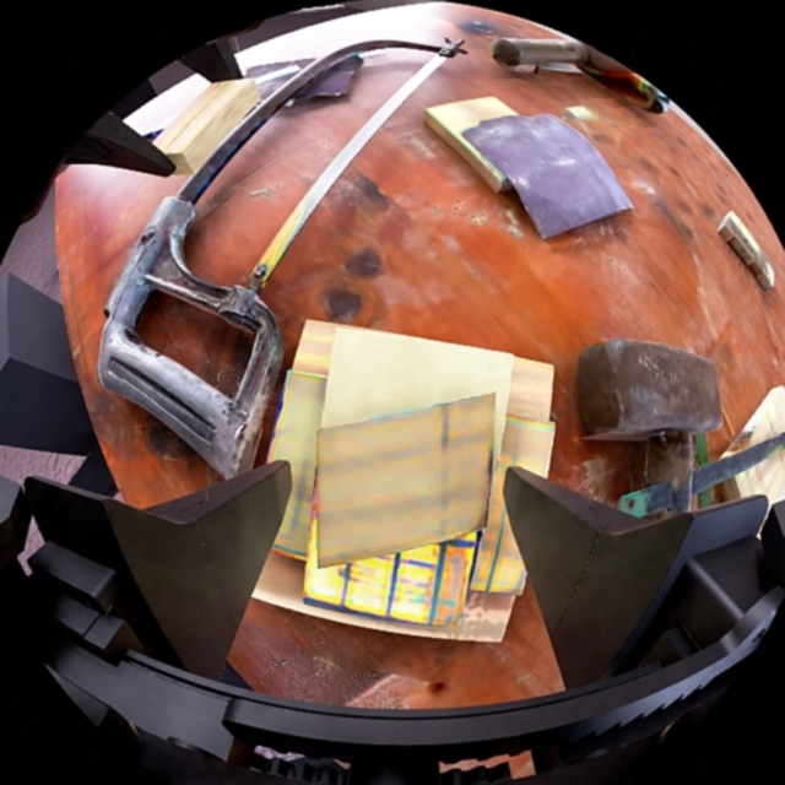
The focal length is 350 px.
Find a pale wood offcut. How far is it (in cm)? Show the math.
Pixel: (373, 498)
Endpoints: (316, 499), (492, 462)
Size in pixels = √((492 − 316)² + (499 − 462)²) = 180 px
Physical size ≈ 5.7 cm
Depth = focal length × physical size / size in pixels = 350 × 5.7 / 180 = 11.1 cm
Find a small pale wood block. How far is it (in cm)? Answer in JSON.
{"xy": [212, 106], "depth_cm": 12.9}
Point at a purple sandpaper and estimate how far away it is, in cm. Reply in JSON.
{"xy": [521, 153], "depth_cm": 19.1}
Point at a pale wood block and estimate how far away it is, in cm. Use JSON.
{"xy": [445, 129], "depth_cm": 20.1}
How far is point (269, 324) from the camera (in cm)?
16.0
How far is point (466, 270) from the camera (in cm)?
18.8
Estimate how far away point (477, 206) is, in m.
0.199
